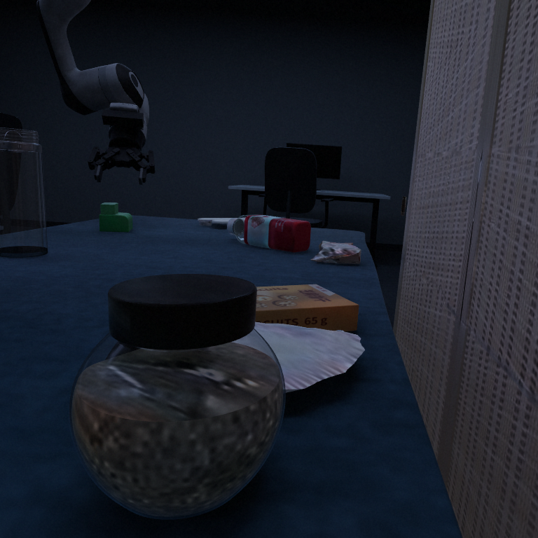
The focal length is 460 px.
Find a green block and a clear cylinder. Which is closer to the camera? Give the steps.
Green block: at (110, 209), depth ≈ 101.4 cm
Clear cylinder: at (13, 225), depth ≈ 68.8 cm
Depths: 68.8 < 101.4
Closer: clear cylinder
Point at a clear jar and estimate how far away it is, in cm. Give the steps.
Position in the image: (165, 466)
Edge pixels: (70, 428), (282, 422)
Size in pixels = √((282 − 70)² + (428 − 422)²) = 212 px
Physical size ≈ 8.6 cm
Depth = focal length × physical size / size in pixels = 460 × 8.6 / 212 = 18.7 cm
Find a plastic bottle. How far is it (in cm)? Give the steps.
Position in the image: (253, 233)
Edge pixels: (269, 248), (274, 216)
Size in pixels = √((274 − 269)² + (248 − 216)²) = 32 px
Physical size ≈ 6.7 cm
Depth = focal length × physical size / size in pixels = 460 × 6.7 / 32 = 96.3 cm
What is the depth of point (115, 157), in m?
1.112
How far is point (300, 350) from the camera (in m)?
0.340
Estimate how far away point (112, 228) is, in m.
1.021
